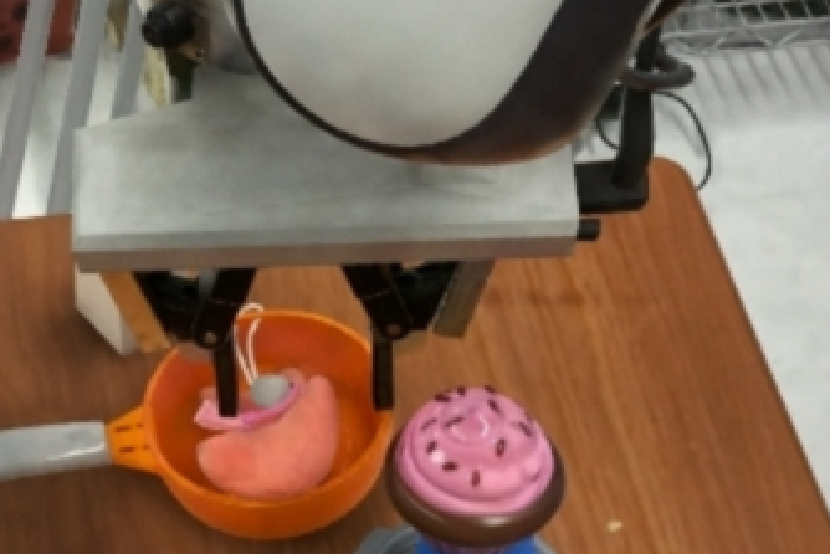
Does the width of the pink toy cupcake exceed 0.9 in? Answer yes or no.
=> yes
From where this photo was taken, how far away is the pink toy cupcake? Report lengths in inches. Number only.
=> 23.7
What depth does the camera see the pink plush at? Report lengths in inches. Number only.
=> 28.9
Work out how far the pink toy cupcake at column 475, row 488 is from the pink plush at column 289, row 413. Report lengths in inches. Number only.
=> 5.5
